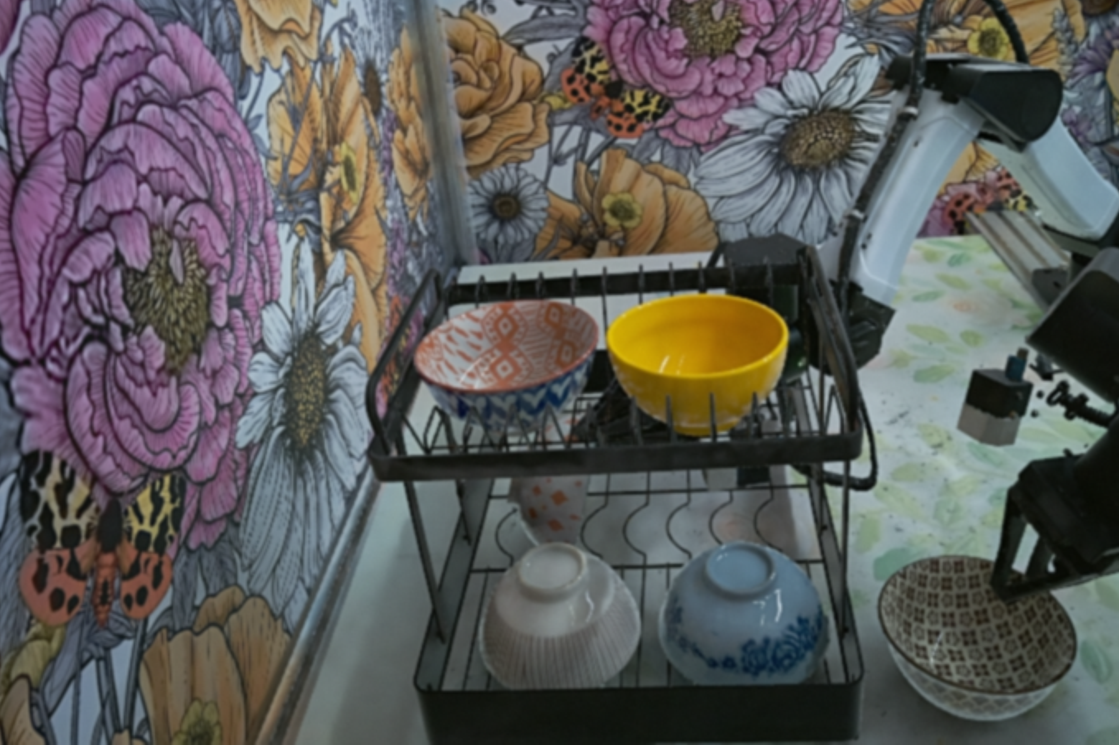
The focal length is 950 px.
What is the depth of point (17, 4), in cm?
48.0
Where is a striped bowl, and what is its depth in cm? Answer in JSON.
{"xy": [566, 609], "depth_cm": 62.9}
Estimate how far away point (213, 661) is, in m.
0.626
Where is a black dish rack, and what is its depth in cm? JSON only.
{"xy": [742, 717], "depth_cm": 57.7}
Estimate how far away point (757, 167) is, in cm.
132.6
